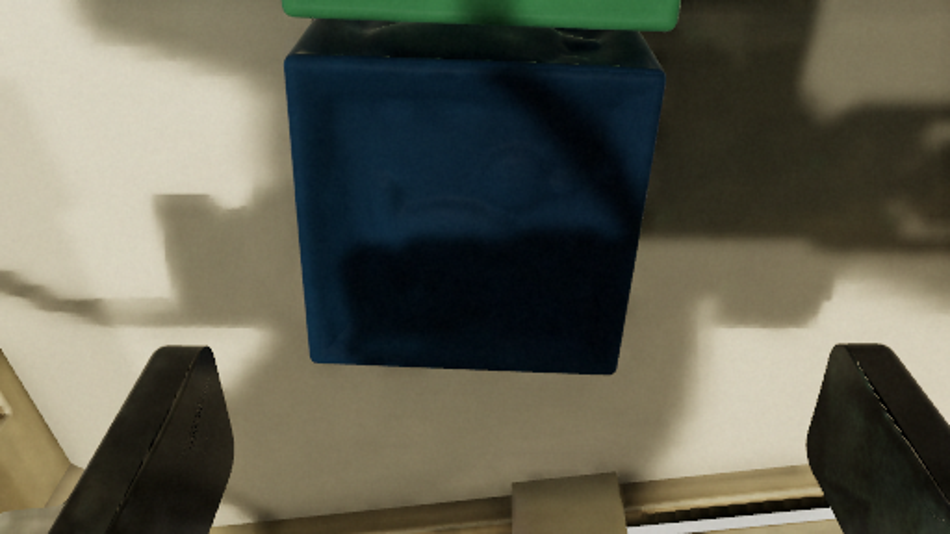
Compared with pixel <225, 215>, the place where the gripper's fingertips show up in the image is lower.
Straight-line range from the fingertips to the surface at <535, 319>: 15 mm.
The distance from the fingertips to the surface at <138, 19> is 104 mm.
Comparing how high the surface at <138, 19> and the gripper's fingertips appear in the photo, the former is higher.
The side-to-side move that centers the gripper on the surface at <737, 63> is 48 mm to the right.
